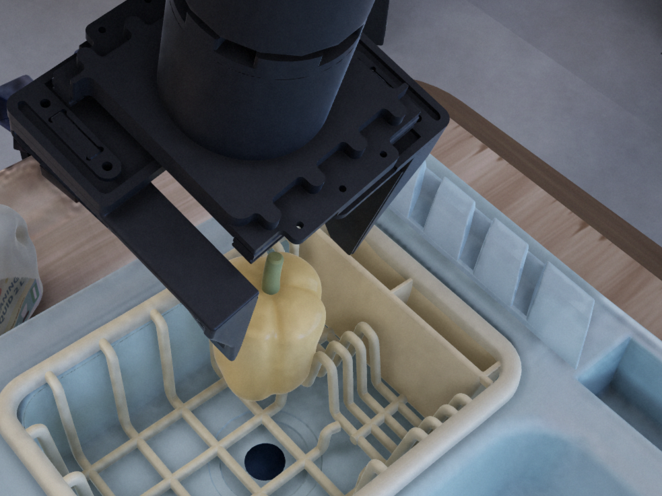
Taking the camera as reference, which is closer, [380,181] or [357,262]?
[380,181]

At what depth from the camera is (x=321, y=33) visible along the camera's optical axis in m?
0.263

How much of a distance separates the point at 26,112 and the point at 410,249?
19.5 centimetres

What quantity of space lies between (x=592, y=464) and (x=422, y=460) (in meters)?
0.071

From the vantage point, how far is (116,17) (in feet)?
1.099

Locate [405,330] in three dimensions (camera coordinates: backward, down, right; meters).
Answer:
(-0.437, 0.035, 0.032)

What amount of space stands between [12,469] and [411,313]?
0.172 m

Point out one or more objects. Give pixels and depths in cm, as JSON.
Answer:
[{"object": "yellow dish rack", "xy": [409, 332], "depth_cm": 43.6}]

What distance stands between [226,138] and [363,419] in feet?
0.582

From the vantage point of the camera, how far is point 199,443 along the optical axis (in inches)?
17.72

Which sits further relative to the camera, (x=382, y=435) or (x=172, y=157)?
(x=382, y=435)

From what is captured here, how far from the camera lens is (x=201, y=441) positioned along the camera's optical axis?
0.451 meters

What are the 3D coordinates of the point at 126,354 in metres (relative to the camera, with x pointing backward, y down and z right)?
(-0.431, 0.045, -0.087)

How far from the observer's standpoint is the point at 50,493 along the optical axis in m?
0.368

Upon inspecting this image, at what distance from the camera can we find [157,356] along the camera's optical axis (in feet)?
1.466

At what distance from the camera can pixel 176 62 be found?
292 millimetres

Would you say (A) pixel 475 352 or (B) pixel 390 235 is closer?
(A) pixel 475 352

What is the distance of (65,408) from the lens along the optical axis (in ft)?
1.340
